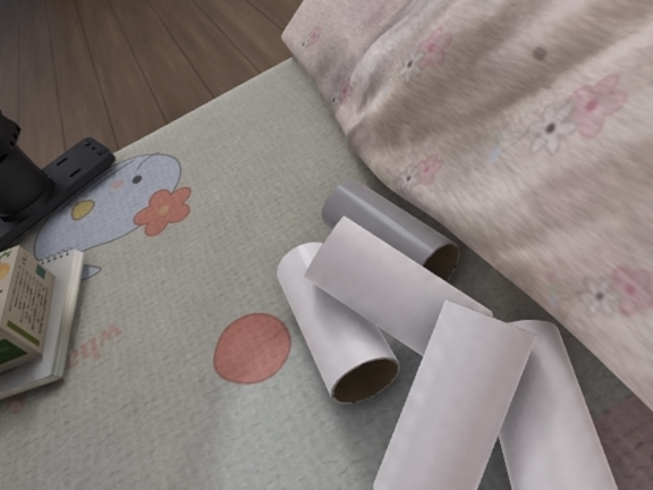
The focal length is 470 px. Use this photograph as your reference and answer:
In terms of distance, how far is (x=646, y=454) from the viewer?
0.24m

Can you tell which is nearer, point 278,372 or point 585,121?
point 585,121

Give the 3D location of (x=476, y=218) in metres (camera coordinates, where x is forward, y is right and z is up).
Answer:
(0.263, 0.082, 0.015)

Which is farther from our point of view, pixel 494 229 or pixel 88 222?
pixel 88 222

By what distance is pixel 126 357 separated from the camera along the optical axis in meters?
0.35

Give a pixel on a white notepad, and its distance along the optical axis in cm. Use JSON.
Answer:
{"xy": [58, 321], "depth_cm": 37.8}

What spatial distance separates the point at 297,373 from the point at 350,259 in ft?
0.32

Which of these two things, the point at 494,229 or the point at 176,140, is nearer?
the point at 494,229

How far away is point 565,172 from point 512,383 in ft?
0.33

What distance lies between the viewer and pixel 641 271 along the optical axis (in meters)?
0.19

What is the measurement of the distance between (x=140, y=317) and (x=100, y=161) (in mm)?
227

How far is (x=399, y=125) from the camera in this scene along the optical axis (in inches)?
13.54

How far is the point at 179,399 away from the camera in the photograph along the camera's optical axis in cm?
31.8

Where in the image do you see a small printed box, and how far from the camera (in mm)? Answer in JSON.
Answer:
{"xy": [18, 287], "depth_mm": 361}

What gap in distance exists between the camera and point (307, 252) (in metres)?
0.31

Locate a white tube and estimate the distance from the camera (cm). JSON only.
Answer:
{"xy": [379, 297], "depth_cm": 25.6}

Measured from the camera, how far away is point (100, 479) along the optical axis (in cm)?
29.5

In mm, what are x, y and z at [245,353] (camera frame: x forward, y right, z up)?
(328, -57, -76)

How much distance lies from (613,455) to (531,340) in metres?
0.09

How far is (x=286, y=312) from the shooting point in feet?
1.12
